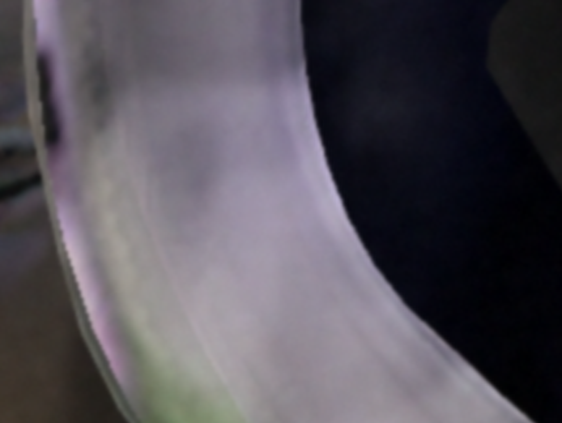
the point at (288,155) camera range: 109 mm
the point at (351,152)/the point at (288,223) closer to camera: The point at (288,223)
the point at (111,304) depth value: 104 mm
